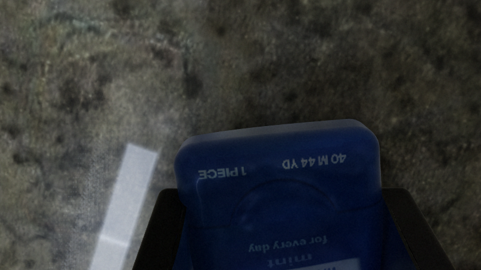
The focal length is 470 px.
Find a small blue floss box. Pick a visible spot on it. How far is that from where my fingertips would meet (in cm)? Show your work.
Where the fingertips would meet: at (282, 225), depth ≈ 10.5 cm
Small blue floss box: at (289, 244), depth ≈ 9.0 cm
Forward = object depth - fingertip depth = 9.0 - 10.5 = -1.5 cm
Right of the fingertips ≈ 0.0 cm
Down from the fingertips ≈ 0.2 cm
Total distance = √(forward² + right² + down²) = √((-1.5)² + 0.0² + 0.2²) = 1.5 cm
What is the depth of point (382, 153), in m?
0.135
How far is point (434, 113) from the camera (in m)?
0.133
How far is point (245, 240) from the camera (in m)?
0.090
